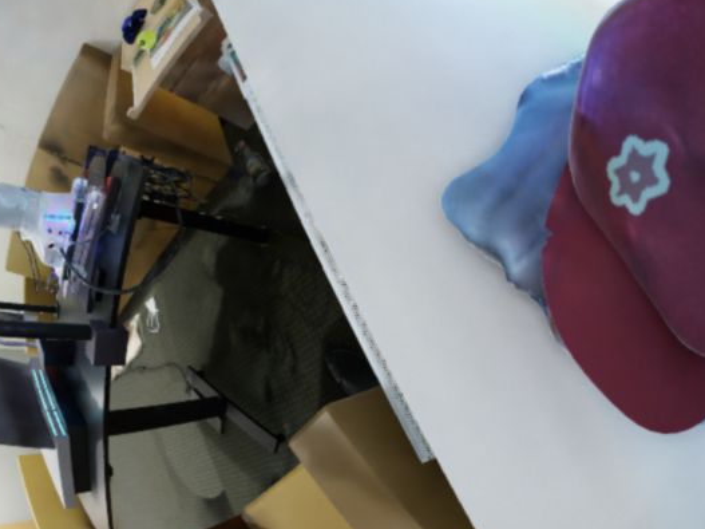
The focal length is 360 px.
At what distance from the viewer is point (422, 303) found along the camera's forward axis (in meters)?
0.28

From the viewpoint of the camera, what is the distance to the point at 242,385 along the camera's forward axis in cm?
147.3

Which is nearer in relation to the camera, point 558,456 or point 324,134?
point 558,456

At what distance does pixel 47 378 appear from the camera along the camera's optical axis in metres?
0.86

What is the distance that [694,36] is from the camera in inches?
2.69

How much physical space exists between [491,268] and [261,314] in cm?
130.6

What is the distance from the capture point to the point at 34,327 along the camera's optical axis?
0.55 metres

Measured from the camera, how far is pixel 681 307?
0.398ft

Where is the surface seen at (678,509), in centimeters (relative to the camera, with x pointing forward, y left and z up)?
(14.1, -23.0, -17.7)

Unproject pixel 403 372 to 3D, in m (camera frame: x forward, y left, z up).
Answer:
(0.276, -0.040, -0.085)

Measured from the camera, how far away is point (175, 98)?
1377 mm

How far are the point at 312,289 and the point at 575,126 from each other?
120.5 cm

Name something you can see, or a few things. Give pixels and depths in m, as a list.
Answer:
- computer screen (4, 410): 0.634 m
- magazine (186, 12): 0.832 m
- dark red cap (686, 214): 0.104 m
- open wooden drawer (143, 83): 0.891 m

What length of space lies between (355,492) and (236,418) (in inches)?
45.60

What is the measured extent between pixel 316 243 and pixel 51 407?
0.98 meters

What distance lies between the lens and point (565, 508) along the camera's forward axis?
0.19 meters

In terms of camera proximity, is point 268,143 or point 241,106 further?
point 241,106

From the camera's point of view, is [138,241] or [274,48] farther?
[138,241]
